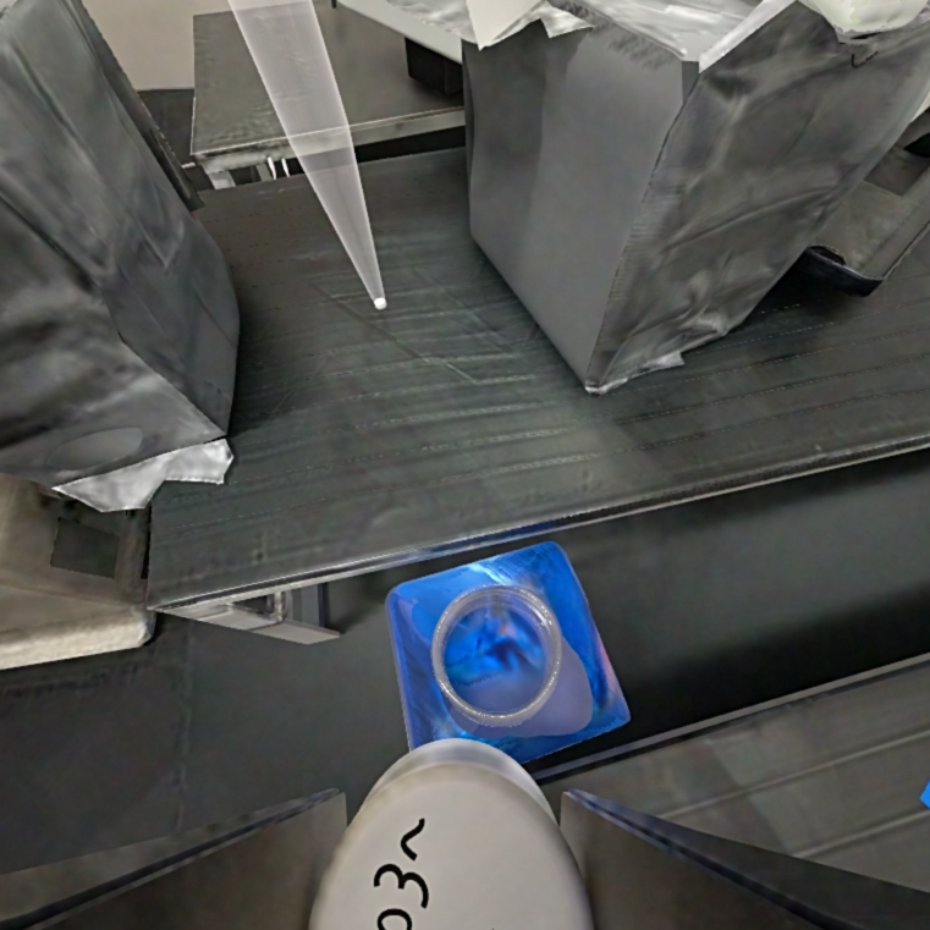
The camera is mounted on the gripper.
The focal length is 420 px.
Is the blue bottle at <456, 656> less than 49 millimetres away from the gripper tips or not? Answer yes or no.
no
